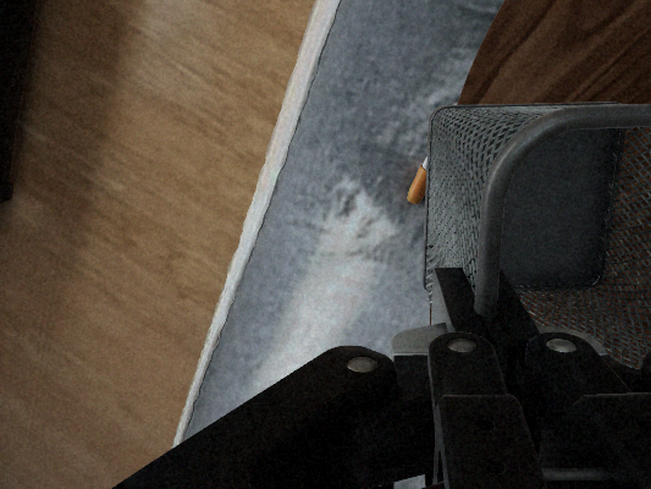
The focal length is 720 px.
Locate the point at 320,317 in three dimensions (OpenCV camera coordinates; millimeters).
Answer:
(-7, 109, 1071)

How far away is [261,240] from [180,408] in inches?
38.75

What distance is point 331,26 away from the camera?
3.105ft

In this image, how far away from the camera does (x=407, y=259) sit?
980 mm

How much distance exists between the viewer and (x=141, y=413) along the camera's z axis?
2.014m

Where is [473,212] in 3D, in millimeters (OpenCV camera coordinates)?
(33, -7, 162)

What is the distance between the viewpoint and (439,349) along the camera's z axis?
0.125 meters

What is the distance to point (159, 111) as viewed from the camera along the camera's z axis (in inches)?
64.51

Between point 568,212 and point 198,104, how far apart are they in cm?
141.6

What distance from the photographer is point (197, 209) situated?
1.692 meters

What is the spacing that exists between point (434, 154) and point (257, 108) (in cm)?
134.2

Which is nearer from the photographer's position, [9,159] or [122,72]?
[122,72]

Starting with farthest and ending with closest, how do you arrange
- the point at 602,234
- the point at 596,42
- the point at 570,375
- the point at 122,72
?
the point at 122,72 → the point at 596,42 → the point at 602,234 → the point at 570,375

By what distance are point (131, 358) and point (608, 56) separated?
1.781m

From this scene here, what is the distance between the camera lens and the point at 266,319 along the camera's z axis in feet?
3.739

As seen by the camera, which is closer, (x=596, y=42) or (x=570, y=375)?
(x=570, y=375)

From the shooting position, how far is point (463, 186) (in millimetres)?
175

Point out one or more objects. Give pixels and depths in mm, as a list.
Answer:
- grey mesh basket [558,185]: 251 mm
